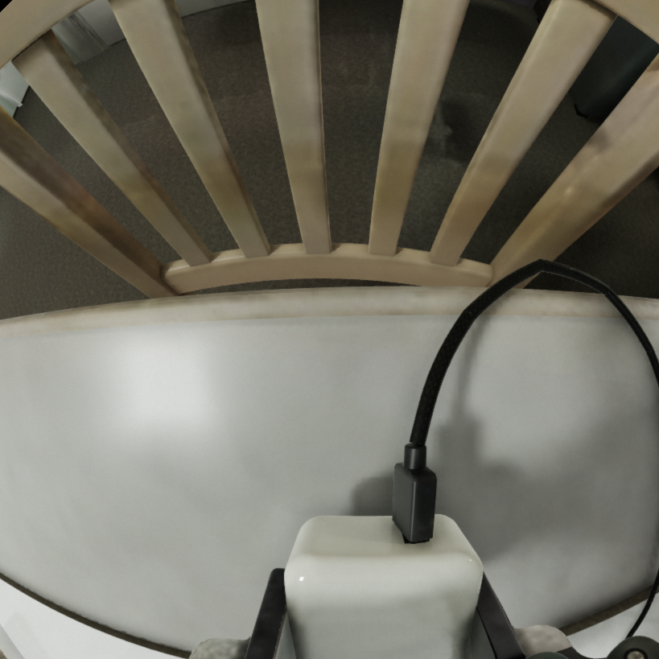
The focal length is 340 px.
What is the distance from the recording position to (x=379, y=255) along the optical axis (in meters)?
0.308

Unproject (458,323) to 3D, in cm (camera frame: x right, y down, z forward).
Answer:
(3.1, -0.2, 7.7)

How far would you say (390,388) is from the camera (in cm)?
10.1

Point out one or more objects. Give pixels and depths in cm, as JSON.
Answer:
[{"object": "chair", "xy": [519, 120], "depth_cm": 13.7}, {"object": "black cable", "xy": [475, 311], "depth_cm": 7.8}, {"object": "white charger", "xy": [380, 585], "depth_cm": 5.4}]

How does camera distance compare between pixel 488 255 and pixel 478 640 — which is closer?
pixel 478 640

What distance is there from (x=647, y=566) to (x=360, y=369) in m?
0.194

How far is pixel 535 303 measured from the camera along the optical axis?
9.8cm

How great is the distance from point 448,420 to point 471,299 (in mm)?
39

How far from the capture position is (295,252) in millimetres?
313

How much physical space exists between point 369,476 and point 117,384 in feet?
0.313

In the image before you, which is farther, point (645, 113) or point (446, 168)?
point (446, 168)

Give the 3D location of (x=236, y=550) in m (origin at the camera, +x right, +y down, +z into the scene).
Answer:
(-0.036, 0.080, 0.103)

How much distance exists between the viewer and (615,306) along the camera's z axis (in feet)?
0.307

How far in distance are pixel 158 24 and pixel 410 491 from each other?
0.201 meters

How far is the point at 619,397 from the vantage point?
9.4 centimetres

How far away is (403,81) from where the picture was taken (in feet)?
0.443

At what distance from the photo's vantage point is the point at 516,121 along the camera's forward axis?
0.138 metres

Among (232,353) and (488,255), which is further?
(488,255)
